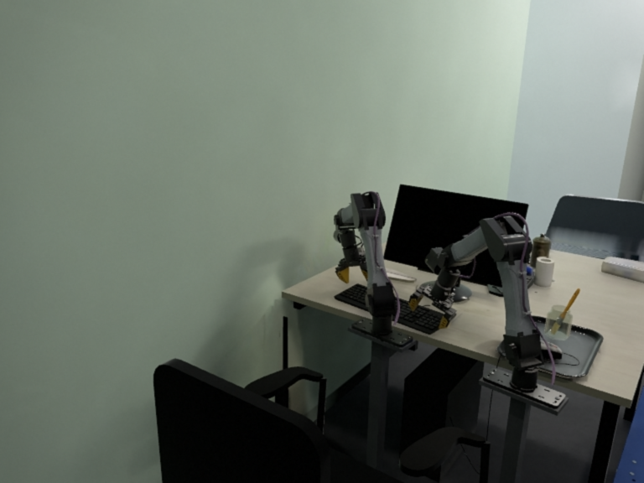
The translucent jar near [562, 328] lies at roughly 5.6 feet from the camera.
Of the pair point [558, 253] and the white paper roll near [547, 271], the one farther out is point [558, 253].
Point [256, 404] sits 3.2 feet from the camera.
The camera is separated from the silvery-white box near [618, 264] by 7.5 feet.
